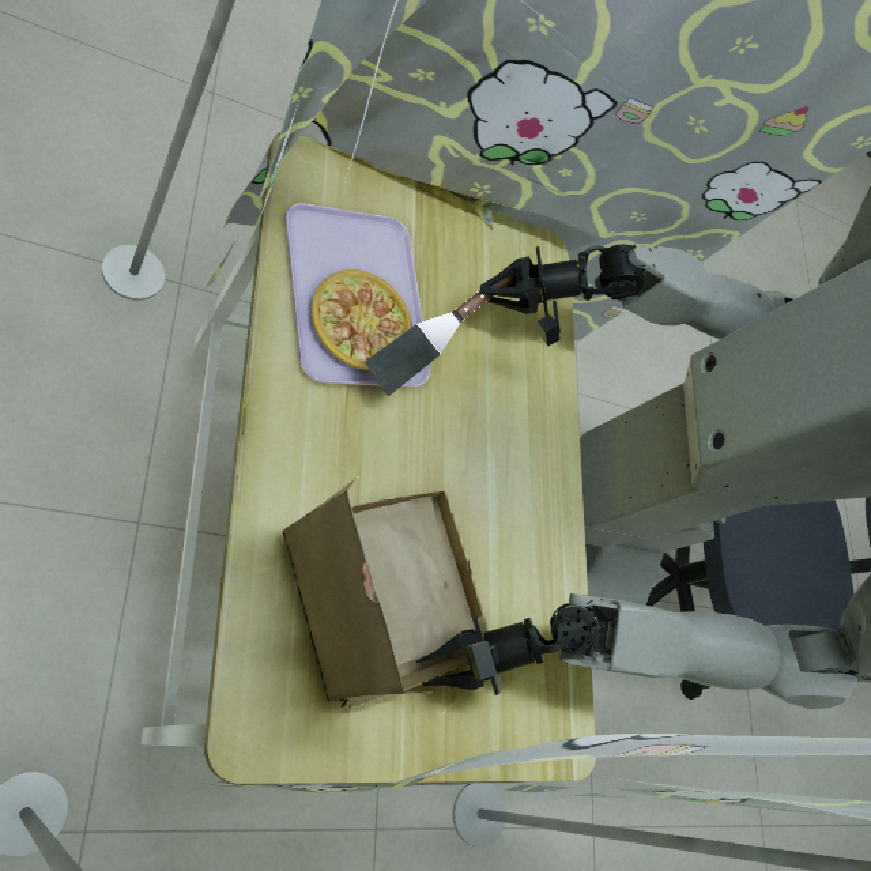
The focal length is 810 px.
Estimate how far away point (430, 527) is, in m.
1.219
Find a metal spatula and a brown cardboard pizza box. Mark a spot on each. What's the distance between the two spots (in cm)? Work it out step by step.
Metal spatula: pixel (393, 374), depth ≈ 120.6 cm
Brown cardboard pizza box: pixel (353, 623), depth ≈ 92.4 cm
Offset across the image ≈ 30.8 cm
Depth offset = 120.6 - 92.4 = 28.2 cm
Total distance = sqrt(offset across the image^2 + depth offset^2) = sqrt(30.8^2 + 28.2^2) = 41.8 cm
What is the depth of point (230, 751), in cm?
99.1
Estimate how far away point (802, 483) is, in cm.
118.1
